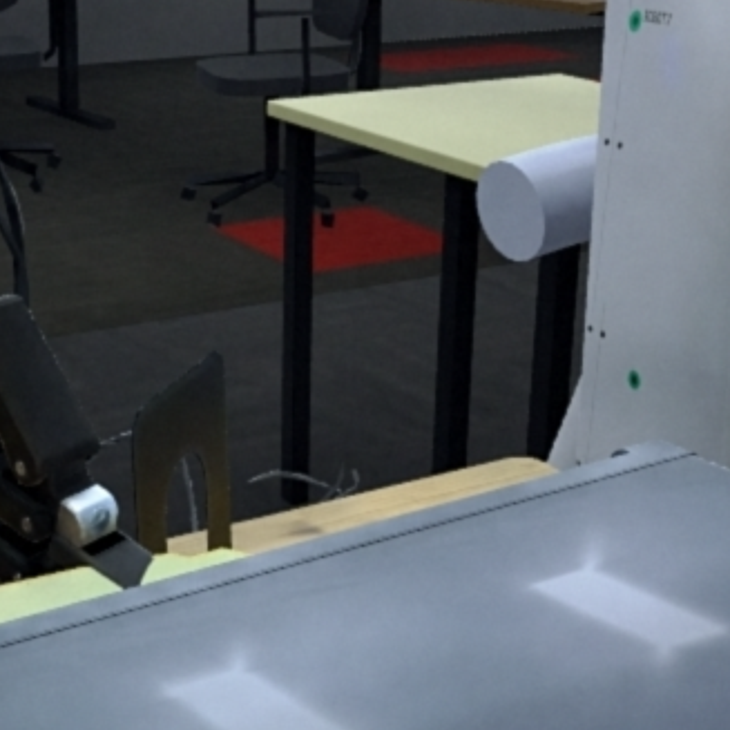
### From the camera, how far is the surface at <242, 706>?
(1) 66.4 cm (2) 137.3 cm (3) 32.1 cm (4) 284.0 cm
3

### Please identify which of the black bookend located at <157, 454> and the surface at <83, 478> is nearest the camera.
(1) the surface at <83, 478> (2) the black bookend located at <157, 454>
1

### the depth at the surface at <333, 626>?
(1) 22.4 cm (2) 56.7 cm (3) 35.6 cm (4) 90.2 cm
3

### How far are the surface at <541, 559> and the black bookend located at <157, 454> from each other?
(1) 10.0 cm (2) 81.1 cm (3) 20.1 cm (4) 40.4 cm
4

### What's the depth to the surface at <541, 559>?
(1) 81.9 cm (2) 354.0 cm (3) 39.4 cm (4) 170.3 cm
3

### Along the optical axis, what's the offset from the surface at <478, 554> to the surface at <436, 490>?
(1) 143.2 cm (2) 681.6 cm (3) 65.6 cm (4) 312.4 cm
3

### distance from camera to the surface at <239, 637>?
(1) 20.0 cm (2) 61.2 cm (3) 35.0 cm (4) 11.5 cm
3

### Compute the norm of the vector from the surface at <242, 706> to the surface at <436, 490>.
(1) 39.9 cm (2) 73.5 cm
2

